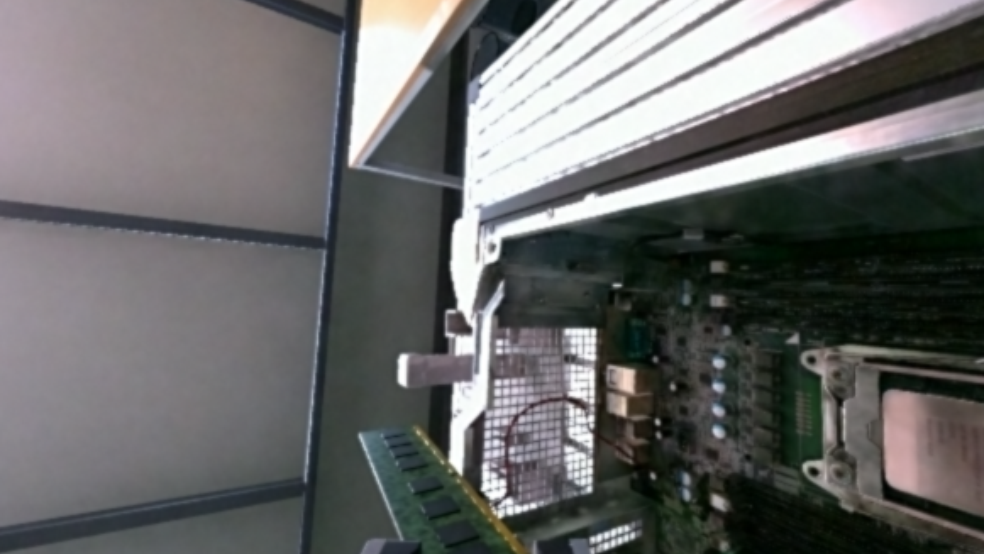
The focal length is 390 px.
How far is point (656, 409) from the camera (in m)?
0.28
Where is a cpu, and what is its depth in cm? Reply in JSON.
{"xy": [981, 456], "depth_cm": 15.0}
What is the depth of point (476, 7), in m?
0.87
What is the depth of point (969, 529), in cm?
15.1
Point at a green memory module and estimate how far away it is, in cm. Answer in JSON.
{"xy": [402, 456], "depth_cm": 17.9}
